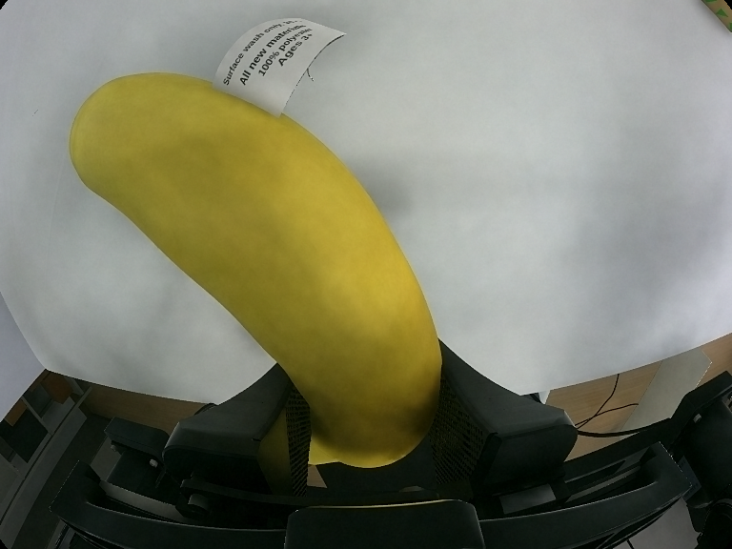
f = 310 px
depth from camera for the yellow plush banana at 172,165
Give it in mm. Answer: about 50 mm
Pixel 460,511 is how far from the camera, in mm? Answer: about 25 mm
From the camera's point of view, which is nearer: pixel 424,149 or pixel 463,270? Answer: pixel 424,149
the depth at pixel 411,150, in mm? Answer: about 142 mm
Where along the depth axis is pixel 490,408, counting from the camera, in mm? Answer: about 63 mm
Give the depth of pixel 444,304 relative to the camera. Give it in mm. Answer: about 183 mm
